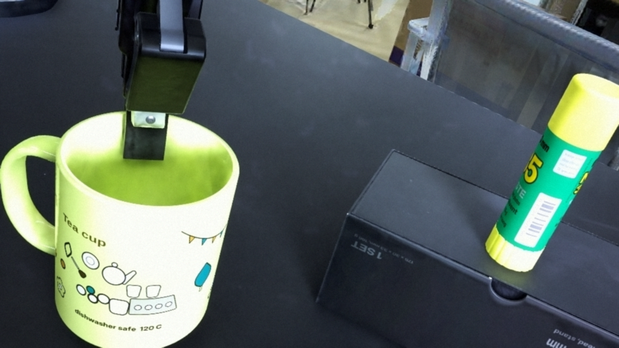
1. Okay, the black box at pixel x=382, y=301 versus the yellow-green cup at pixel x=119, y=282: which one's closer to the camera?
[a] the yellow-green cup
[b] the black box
[a] the yellow-green cup
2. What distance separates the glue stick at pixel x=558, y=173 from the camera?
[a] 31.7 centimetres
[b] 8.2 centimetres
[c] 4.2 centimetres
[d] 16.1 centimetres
[a] 31.7 centimetres
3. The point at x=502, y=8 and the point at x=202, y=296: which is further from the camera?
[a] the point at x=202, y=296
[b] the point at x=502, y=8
[b] the point at x=502, y=8
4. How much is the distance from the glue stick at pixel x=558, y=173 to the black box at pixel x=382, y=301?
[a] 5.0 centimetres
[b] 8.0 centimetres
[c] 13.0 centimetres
[c] 13.0 centimetres
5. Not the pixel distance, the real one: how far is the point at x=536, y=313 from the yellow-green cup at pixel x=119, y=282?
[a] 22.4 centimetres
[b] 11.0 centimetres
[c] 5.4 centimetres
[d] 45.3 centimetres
[a] 22.4 centimetres
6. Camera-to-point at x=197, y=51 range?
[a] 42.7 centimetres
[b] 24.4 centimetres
[b] 24.4 centimetres
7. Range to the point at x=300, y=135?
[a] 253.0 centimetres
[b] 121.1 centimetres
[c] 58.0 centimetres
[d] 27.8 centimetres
[c] 58.0 centimetres
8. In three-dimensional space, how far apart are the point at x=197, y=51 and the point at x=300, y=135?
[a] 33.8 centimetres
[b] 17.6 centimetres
[a] 33.8 centimetres
